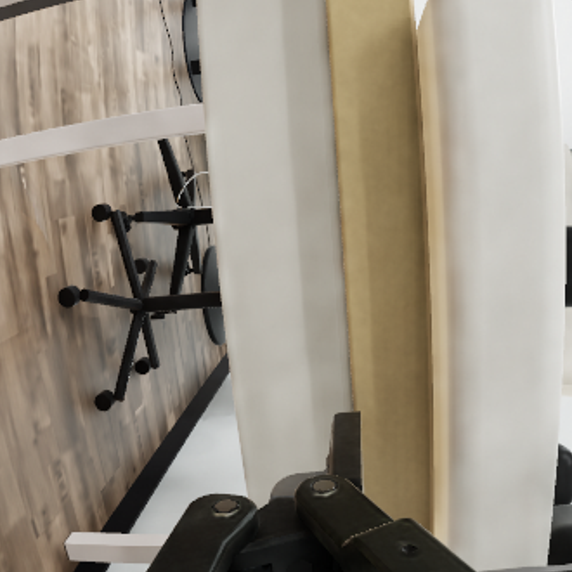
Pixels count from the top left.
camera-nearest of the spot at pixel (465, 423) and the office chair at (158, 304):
the spot at pixel (465, 423)
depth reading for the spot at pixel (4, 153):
1157 millimetres
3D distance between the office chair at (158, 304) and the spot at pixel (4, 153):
661 millimetres
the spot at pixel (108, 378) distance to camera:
1706 millimetres
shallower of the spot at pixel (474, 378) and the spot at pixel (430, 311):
the spot at pixel (474, 378)
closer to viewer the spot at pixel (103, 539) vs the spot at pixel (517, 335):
the spot at pixel (517, 335)
